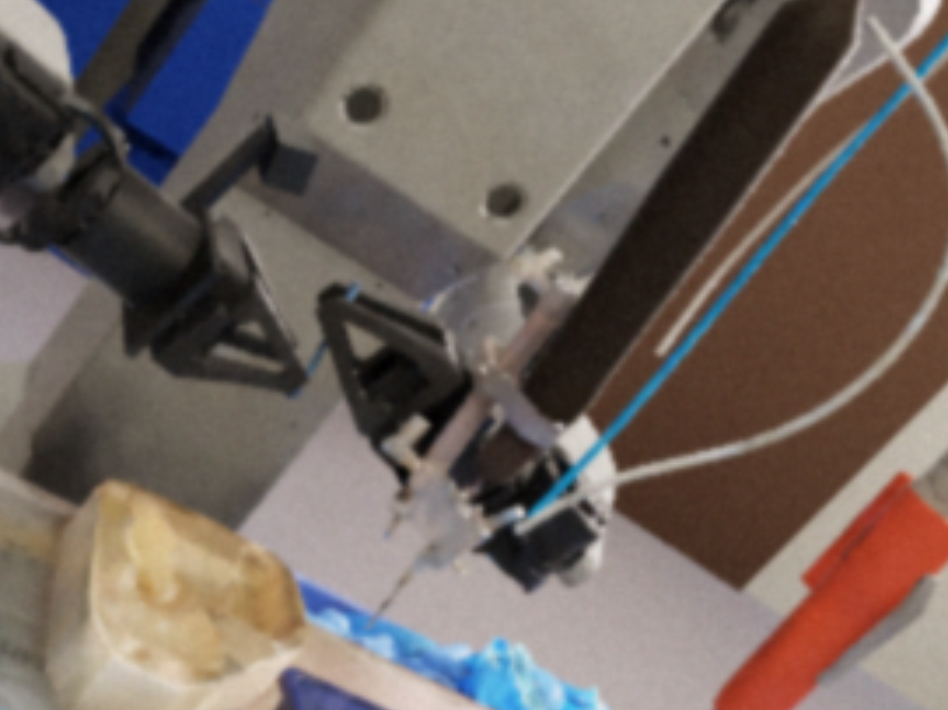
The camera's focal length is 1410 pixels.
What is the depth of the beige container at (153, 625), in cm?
86.5
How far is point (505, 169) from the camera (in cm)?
94.1
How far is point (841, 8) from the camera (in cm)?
57.9
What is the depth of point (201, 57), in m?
2.680
